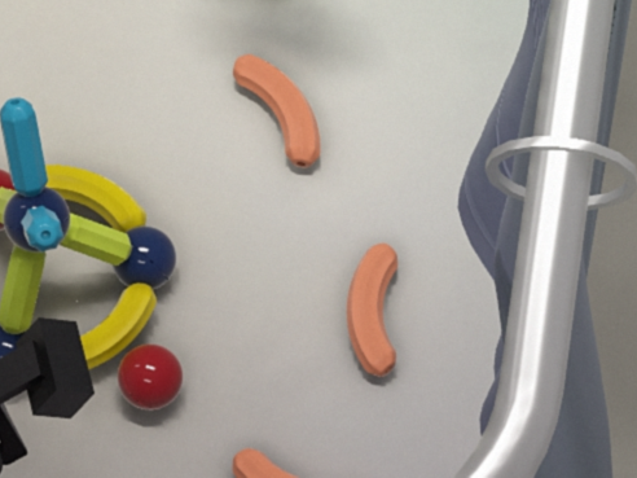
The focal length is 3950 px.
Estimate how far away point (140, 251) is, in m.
2.128
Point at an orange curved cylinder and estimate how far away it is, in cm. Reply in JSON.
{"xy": [297, 147], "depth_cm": 217.2}
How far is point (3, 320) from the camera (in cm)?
210.3
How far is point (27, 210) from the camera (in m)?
2.053
